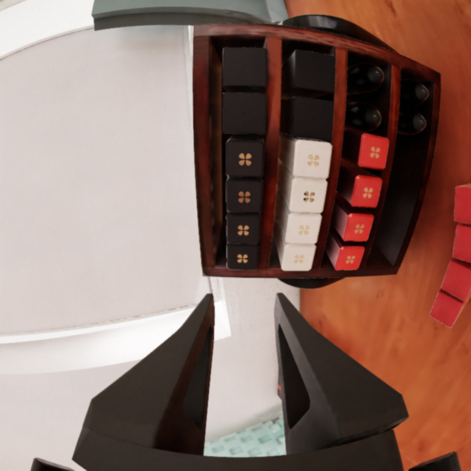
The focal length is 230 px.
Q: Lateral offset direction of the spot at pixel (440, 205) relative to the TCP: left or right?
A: right
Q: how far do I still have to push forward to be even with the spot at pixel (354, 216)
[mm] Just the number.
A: 42
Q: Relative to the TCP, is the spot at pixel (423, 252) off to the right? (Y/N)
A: Y
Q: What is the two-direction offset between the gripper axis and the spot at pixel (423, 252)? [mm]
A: 181 to the right, 19 down
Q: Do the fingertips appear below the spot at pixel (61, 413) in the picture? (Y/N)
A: N
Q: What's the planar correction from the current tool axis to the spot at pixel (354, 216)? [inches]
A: 2.7 to the right, 1.1 up
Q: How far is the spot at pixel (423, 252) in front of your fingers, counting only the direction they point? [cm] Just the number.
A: 6.6
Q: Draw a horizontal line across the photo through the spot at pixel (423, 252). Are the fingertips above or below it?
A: below
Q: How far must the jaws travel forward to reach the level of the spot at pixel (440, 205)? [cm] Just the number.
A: 6.8
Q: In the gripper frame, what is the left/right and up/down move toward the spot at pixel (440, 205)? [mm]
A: 181 to the right, 32 up
